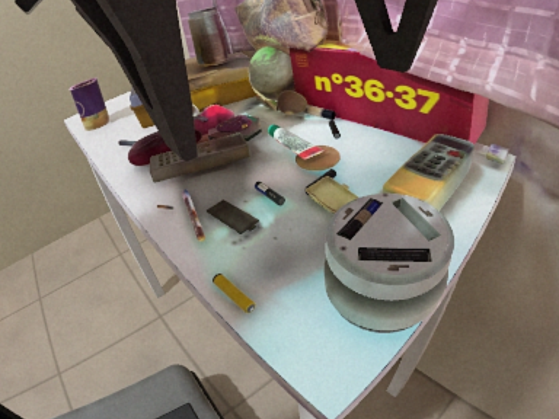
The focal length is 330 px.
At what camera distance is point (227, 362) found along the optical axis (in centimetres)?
95.0

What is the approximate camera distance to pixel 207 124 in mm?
489

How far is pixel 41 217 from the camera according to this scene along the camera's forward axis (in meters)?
1.394

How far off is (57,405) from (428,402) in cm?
114.4

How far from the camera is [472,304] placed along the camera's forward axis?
1.961 feet

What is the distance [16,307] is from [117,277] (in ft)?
1.785

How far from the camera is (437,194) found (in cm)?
27.0

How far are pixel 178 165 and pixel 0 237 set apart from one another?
156.9 centimetres

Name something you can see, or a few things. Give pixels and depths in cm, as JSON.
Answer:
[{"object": "round ball", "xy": [262, 79], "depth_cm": 51.1}, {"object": "small remote control", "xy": [160, 162], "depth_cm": 40.8}, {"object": "round light", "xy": [417, 220], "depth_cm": 22.9}, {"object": "zip pouch", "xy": [284, 19], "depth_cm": 43.3}]

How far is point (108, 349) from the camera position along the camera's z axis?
988 millimetres

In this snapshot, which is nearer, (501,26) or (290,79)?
(501,26)

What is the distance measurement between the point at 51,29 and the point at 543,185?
5.737ft

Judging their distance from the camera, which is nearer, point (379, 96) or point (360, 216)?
point (360, 216)

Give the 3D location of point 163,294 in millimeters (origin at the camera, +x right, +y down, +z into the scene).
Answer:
(-435, 336, 1186)

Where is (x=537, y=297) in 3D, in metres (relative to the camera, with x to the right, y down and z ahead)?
(0.473, 0.172, 0.462)

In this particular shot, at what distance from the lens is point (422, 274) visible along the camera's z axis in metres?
0.188

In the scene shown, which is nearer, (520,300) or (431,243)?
(431,243)

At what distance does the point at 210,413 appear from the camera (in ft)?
2.139
